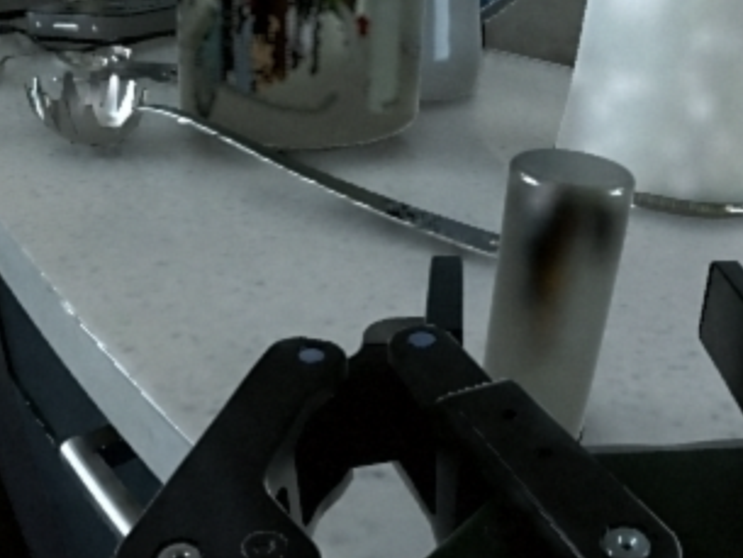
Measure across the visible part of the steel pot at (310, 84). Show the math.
Real size ≈ 15.0 cm
Edges: (178, 44), (421, 69)
Size in the image = √((421 - 178)² + (69 - 44)²) = 244 px
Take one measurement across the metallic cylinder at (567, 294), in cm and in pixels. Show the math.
Real size ≈ 3.0 cm
Edges: (494, 280), (611, 303)
Size in the image = √((611 - 494)² + (303 - 280)²) = 119 px
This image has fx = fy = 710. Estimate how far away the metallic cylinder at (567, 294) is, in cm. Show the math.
Depth = focal length × real size / size in the image = 710 × 3.0 / 119 = 17.9 cm
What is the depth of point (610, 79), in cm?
37.9
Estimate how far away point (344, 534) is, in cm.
15.5
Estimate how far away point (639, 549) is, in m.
0.066
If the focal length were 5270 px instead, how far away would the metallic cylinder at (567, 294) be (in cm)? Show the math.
Depth = focal length × real size / size in the image = 5270 × 3.0 / 119 = 132.9 cm
